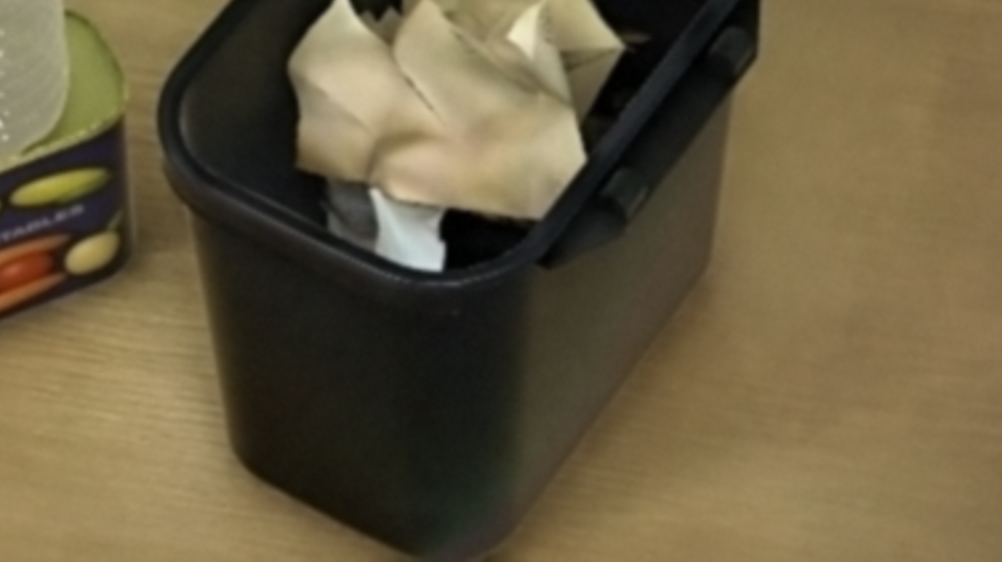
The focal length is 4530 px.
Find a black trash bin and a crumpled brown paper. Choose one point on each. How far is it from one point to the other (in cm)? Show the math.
Black trash bin: pixel (369, 358), depth ≈ 132.9 cm
Crumpled brown paper: pixel (438, 73), depth ≈ 137.1 cm
Offset in the image plane ≈ 8.6 cm
Depth offset = 137.1 - 132.9 = 4.2 cm
Distance = √(offset in the image plane² + depth offset²) = √(8.6² + 4.2²) = 9.6 cm
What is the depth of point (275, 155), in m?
1.405
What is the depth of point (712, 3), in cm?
134.4
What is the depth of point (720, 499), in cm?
142.7
